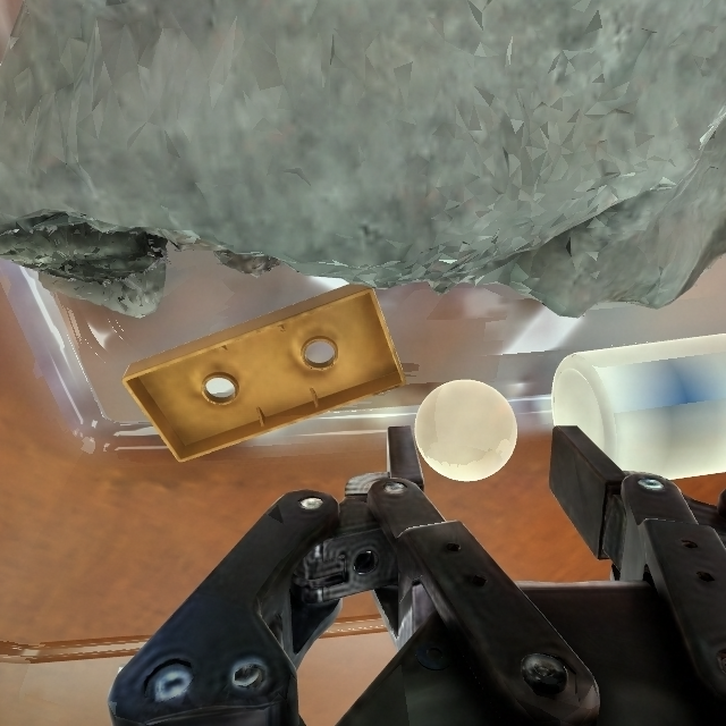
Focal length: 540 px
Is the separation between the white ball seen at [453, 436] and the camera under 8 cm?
no

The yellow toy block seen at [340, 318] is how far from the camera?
about 18.0 cm

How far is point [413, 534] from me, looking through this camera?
about 9.3 cm

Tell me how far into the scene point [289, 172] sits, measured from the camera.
about 10.4 cm

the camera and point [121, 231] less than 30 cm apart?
yes

